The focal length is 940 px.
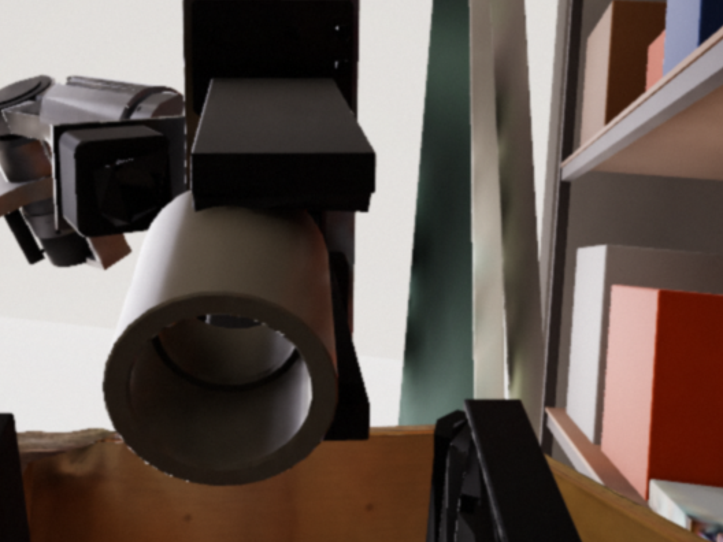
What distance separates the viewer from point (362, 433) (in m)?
0.160

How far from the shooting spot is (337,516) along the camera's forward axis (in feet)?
2.388

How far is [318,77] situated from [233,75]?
2.0 centimetres

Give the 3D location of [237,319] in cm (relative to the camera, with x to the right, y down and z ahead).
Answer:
(-2.4, 0.9, 18.4)

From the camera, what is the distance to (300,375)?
14.4 centimetres

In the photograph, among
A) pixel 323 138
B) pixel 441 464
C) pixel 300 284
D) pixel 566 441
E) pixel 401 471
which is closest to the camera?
pixel 441 464

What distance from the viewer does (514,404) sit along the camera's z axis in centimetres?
11.0

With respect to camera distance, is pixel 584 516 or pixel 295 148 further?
pixel 584 516

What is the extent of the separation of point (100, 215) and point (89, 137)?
1.9 centimetres

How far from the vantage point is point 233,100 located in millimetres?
187

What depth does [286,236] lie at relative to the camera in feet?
0.469

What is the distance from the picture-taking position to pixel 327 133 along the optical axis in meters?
0.158

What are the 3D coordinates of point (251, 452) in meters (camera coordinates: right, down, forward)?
(-0.016, 0.026, 0.138)

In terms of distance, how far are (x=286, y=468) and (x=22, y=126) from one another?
0.527 m

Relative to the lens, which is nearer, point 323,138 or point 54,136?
point 323,138

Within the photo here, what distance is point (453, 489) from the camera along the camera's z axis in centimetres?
10.3

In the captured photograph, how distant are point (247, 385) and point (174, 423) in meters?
0.015
